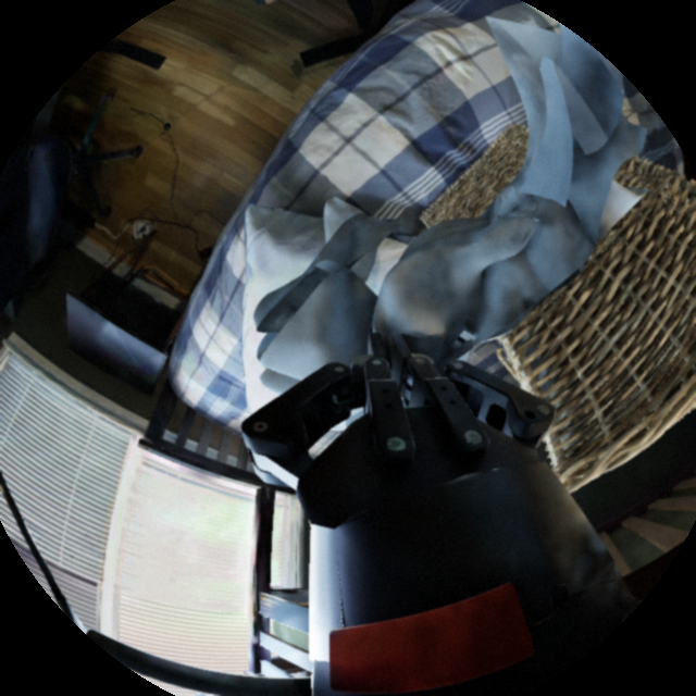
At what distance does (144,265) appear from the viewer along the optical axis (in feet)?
3.913

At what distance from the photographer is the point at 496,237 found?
0.389ft

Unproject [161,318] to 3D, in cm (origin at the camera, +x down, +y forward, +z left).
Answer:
(-16.4, 121.4, 102.1)

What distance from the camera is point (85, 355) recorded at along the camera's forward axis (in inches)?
29.24

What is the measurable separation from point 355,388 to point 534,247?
0.379 ft

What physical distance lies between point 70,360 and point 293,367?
1271 millimetres

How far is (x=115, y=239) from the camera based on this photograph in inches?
40.96

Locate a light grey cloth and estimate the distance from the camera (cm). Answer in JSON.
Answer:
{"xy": [498, 278], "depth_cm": 12.8}

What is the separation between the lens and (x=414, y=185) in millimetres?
425

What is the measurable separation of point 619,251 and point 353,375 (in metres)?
0.289

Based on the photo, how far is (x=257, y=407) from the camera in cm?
75.1

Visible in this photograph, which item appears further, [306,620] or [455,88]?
[306,620]

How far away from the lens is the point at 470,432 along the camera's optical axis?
0.078 m

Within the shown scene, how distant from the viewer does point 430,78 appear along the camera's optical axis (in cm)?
27.6

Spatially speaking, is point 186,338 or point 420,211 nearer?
point 420,211

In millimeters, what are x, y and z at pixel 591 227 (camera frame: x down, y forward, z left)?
(-56, 79, -114)

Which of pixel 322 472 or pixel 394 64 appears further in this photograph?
pixel 394 64
